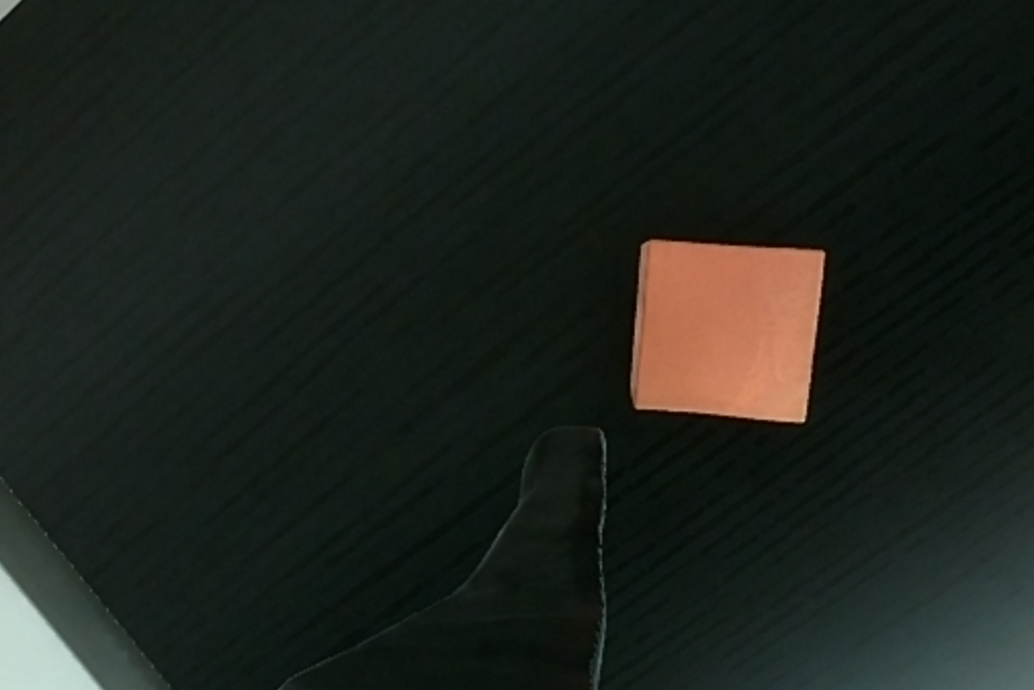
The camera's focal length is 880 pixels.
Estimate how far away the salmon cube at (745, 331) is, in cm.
17.7
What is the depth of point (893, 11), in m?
0.20
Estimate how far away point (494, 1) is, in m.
0.21
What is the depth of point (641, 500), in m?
0.22
